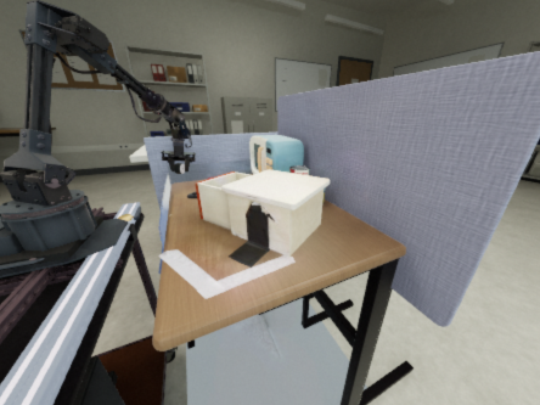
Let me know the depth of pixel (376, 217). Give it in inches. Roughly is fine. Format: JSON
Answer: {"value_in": 16}
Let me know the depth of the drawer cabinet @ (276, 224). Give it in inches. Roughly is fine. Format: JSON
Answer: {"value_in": 13}
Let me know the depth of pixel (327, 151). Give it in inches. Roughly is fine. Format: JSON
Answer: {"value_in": 21}
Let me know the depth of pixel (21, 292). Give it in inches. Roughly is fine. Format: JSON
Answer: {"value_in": 12}
